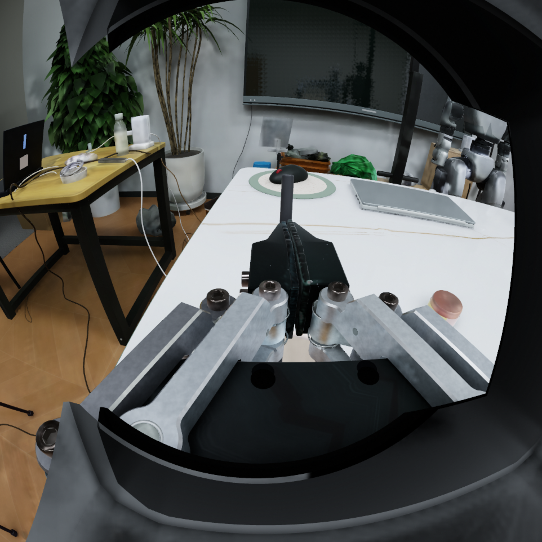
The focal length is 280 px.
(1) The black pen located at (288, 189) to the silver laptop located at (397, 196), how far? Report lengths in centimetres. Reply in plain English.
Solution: They're about 58.4 cm apart.
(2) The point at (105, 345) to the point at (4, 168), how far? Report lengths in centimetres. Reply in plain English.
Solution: They're about 89.8 cm apart.
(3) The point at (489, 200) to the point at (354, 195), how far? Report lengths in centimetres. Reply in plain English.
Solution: They're about 70.8 cm apart.
